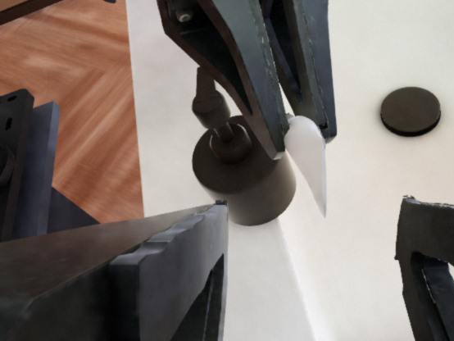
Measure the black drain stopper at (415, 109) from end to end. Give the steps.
Actual size ≈ 6.5 cm
Endpoints: (381, 109), (440, 109)
Size in pixels = 440 - 381 = 59 px
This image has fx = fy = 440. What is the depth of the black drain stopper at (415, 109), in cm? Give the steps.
Distance = focal length * actual size / size in pixels = 440 * 6.5 / 59 = 48.5 cm
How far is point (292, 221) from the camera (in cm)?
40.3
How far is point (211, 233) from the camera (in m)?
0.070
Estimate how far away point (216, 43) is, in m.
0.161
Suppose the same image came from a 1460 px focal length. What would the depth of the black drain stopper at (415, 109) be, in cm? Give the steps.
Distance = focal length * actual size / size in pixels = 1460 * 6.5 / 59 = 160.8 cm
